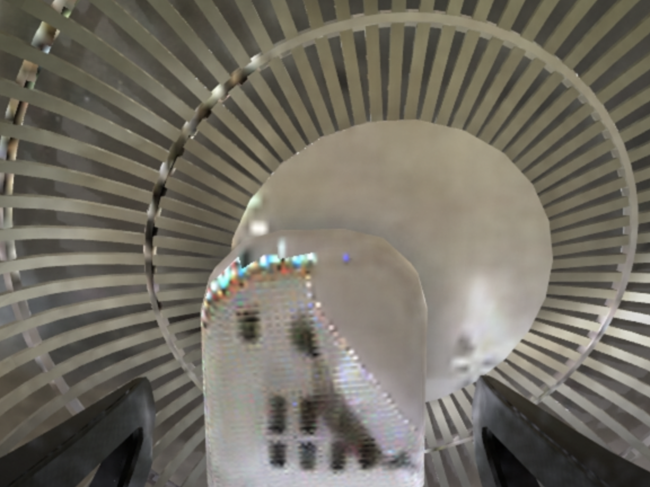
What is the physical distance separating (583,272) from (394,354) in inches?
2.36

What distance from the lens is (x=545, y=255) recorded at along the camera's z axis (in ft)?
0.332

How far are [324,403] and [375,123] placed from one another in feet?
0.224

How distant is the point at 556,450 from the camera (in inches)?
2.65

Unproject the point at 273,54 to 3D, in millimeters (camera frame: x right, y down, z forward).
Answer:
(-11, -41, 80)

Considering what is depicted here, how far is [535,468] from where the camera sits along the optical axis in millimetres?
73

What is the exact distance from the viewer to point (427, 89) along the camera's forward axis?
8.5 centimetres

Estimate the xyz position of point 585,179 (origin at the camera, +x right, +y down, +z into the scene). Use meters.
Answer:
(0.065, -0.016, 0.095)

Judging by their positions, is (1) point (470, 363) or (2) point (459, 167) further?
(1) point (470, 363)

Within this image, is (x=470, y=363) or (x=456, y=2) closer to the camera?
(x=456, y=2)

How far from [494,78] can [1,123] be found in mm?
104

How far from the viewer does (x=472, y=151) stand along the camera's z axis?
90mm

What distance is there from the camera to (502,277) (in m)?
0.103

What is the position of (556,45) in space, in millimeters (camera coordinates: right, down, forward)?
(50, -43, 81)

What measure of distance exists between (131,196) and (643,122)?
0.399 feet

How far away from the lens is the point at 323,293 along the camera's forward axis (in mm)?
83

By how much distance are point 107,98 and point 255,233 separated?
0.144 feet

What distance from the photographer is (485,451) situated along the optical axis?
0.300ft

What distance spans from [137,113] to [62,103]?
0.014 m

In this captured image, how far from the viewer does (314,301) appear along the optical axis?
0.084 metres
